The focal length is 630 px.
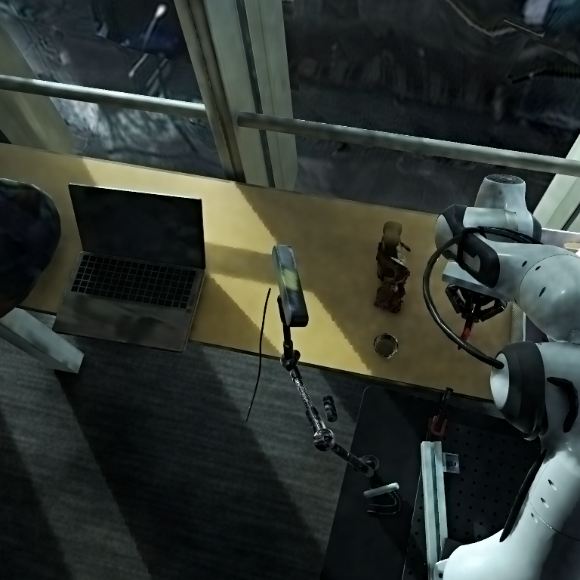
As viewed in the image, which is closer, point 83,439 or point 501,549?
point 501,549

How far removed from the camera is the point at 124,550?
2.058 m

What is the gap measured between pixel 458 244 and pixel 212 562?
57.80 inches

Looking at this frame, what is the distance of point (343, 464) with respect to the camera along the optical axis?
2.115 meters

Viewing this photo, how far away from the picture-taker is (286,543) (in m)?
2.034

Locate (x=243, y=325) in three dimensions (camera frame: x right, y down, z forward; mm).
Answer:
(-113, 85, 1527)

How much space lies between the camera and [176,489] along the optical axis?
211.9 cm

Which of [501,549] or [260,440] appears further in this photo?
[260,440]

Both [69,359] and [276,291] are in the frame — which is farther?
[69,359]

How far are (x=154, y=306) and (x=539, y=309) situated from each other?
98.0 centimetres

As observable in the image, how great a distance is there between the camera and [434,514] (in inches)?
50.38

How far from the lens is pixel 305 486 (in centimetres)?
209.6

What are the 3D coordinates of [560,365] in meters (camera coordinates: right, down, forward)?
(0.330, 0.092, 0.760)

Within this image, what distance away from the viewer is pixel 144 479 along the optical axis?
7.017 feet

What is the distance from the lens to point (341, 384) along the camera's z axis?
7.278 ft

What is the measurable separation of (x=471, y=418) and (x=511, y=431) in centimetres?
8.9

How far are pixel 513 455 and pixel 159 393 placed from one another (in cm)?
130.1
